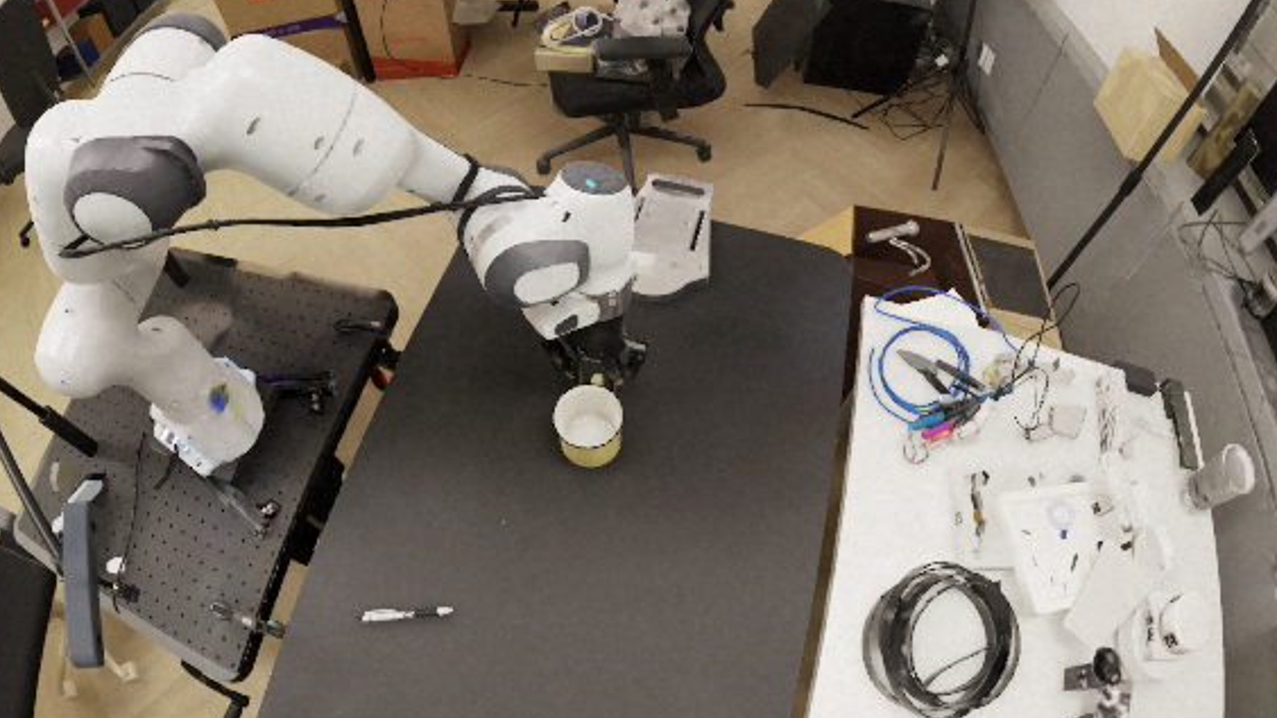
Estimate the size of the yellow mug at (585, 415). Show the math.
Real size ≈ 11.0 cm
Edge pixels: (570, 389), (611, 458)
Size in the image = √((611 - 570)² + (458 - 389)²) = 80 px
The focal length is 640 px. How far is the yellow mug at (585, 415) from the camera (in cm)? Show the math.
Distance = focal length · real size / size in the image = 640 · 11.0 / 80 = 88.0 cm
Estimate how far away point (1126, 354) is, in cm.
150.5
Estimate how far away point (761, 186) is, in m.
2.242
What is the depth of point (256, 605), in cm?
74.7
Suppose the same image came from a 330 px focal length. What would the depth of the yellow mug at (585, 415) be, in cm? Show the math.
Distance = focal length · real size / size in the image = 330 · 11.0 / 80 = 45.4 cm
